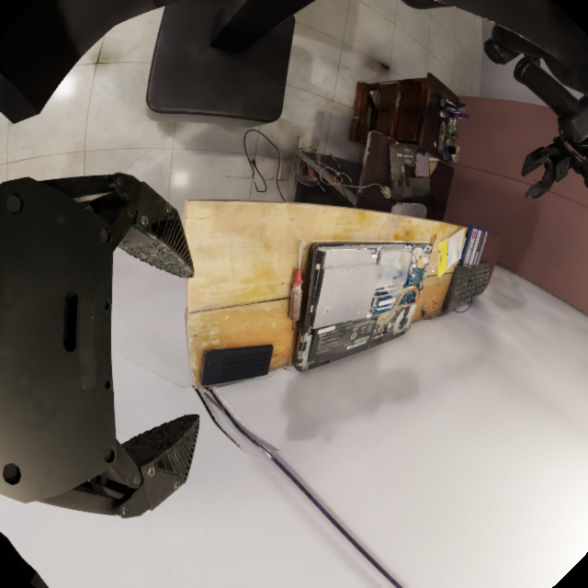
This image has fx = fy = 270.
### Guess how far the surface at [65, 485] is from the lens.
Approx. 3.8 cm.

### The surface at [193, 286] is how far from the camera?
Approx. 31.1 cm.

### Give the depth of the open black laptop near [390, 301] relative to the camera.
Approx. 51.2 cm.

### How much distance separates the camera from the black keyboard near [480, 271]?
Approx. 83.4 cm.

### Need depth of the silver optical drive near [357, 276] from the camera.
Approx. 42.6 cm.

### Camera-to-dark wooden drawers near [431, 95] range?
Approx. 100.2 cm.

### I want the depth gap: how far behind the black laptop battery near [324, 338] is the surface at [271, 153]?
Approx. 90.7 cm.

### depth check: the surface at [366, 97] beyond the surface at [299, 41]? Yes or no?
Yes.

